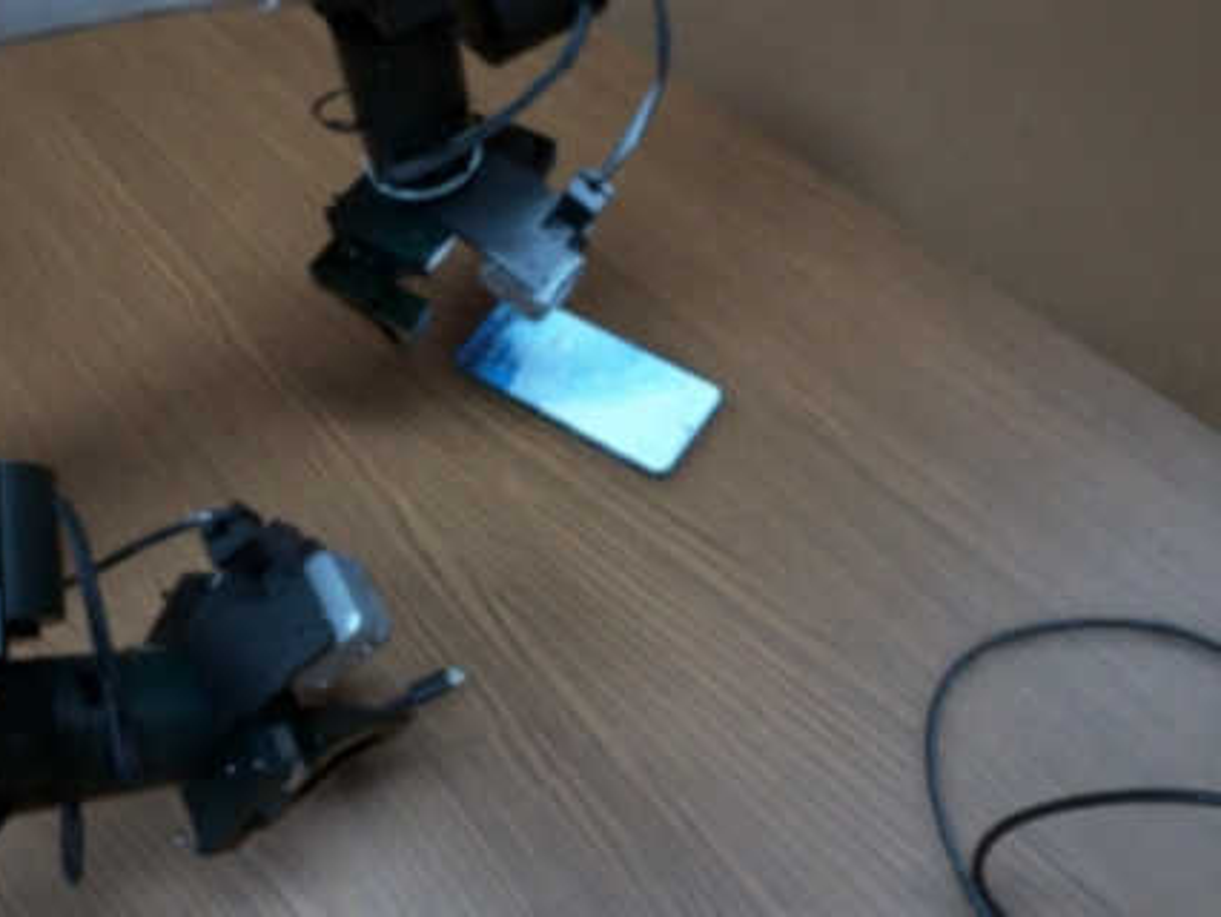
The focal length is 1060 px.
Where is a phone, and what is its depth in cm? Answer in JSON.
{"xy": [497, 356], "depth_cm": 66.5}
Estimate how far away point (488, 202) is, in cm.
53.3
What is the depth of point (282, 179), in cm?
78.2
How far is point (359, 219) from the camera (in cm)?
54.6
